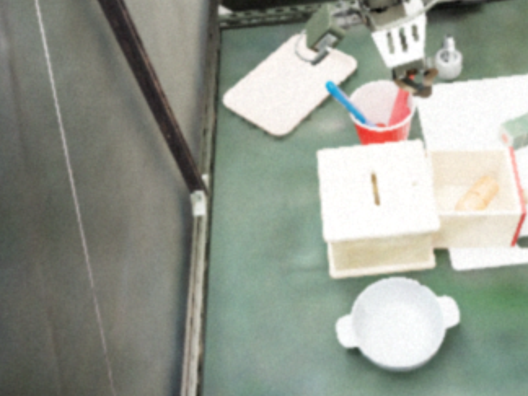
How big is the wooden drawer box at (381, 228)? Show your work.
True size ~ 18.2 cm
Opposite edges: (372, 145), (386, 273)
Size in pixels = sqrt((386 - 372)**2 + (273 - 145)**2) = 129 px
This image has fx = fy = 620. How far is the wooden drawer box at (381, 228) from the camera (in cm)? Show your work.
Distance from the camera = focal length * true size / size in pixels = 620 * 18.2 / 129 = 87.5 cm
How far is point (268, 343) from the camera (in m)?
0.824
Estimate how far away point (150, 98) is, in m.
0.764
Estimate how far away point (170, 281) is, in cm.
85.4
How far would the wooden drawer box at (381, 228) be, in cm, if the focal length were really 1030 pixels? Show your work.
Distance from the camera = focal length * true size / size in pixels = 1030 * 18.2 / 129 = 145.3 cm
